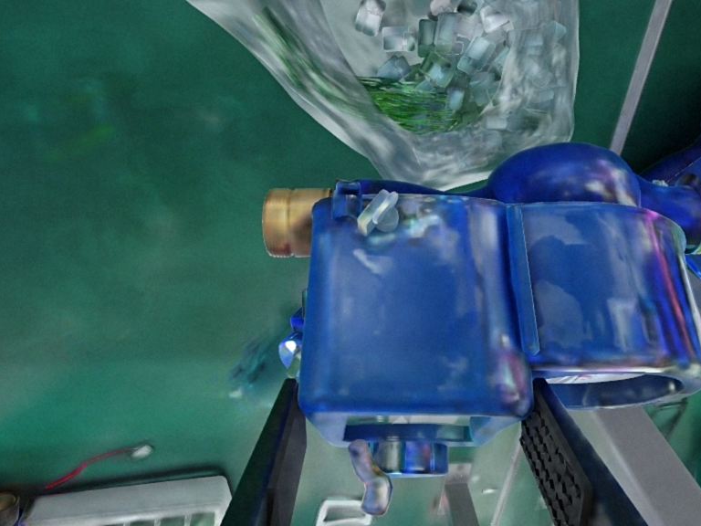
* **closest between the spot at pixel 430,363 and the spot at pixel 478,28:** The spot at pixel 430,363.
* **nearer the camera, the spot at pixel 587,400 or the translucent plastic block at pixel 393,39:** The spot at pixel 587,400.
* **the spot at pixel 452,10 camera distance:** 13.6 inches.
* **direct distance the spot at pixel 417,52–the translucent plastic block at pixel 393,39:** 0.8 inches.
* **the spot at pixel 417,52 range from camera:** 14.1 inches.
